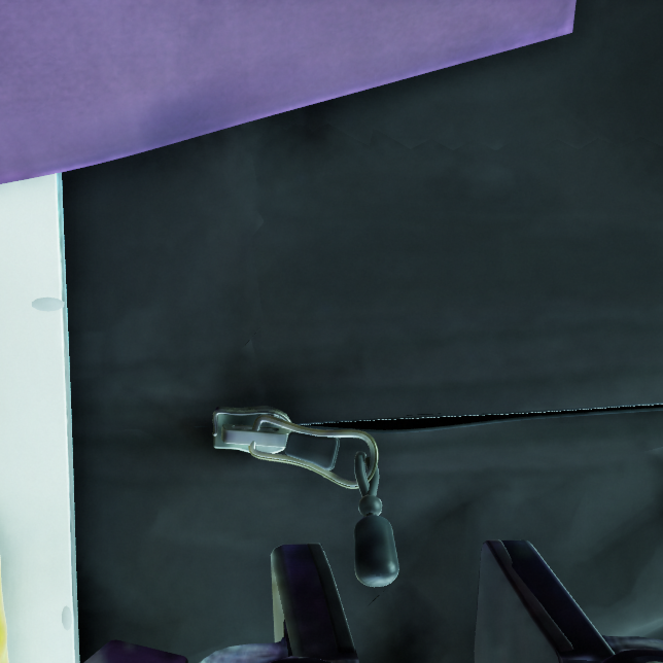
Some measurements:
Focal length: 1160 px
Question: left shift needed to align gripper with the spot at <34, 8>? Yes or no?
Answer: Yes

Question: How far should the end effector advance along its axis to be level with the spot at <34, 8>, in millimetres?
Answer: 20 millimetres

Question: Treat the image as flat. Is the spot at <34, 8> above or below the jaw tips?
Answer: Above

